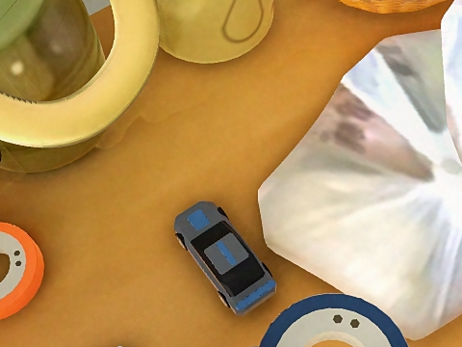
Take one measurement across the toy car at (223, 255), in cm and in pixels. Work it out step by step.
Physical size: about 2.8 cm
Edges: (203, 271), (244, 241)
Size in pixels = sqrt((244 - 203)^2 + (271 - 241)^2) = 51 px
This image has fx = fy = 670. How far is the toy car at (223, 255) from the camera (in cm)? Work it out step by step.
Depth = focal length * physical size / size in pixels = 670 * 2.8 / 51 = 36.8 cm
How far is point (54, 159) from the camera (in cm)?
37.9
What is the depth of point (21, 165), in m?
0.377
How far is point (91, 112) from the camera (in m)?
0.318
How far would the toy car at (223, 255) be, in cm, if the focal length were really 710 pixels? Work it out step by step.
Depth = focal length * physical size / size in pixels = 710 * 2.8 / 51 = 39.0 cm
